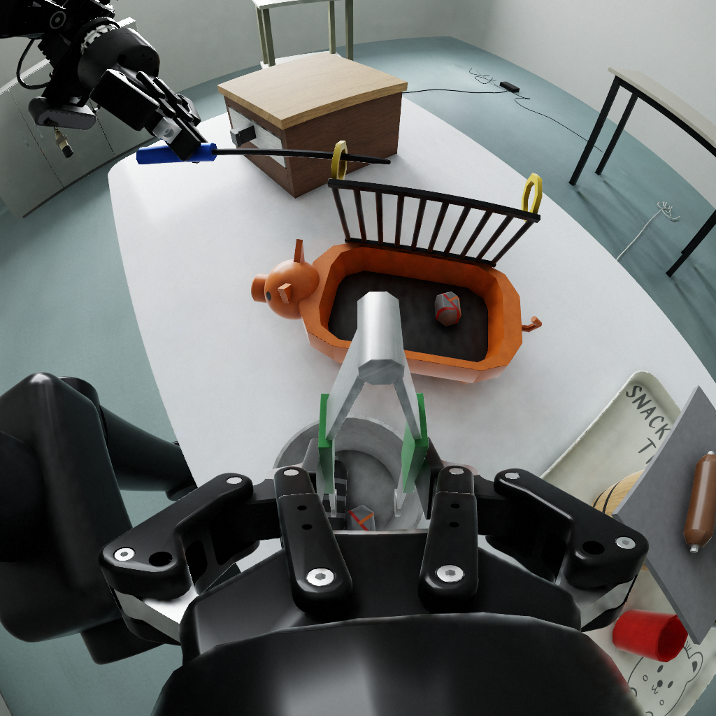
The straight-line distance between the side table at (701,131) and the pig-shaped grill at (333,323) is 176.1 centimeters.
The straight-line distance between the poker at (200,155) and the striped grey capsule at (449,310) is 25.5 centimeters.
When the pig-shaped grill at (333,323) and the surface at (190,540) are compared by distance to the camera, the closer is the surface at (190,540).
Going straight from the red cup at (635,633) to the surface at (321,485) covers 32.8 centimeters.
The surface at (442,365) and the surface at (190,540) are 24.5 centimeters apart.
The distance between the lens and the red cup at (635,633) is 19.8 centimeters.
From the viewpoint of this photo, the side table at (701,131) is 84.6 centimeters away.
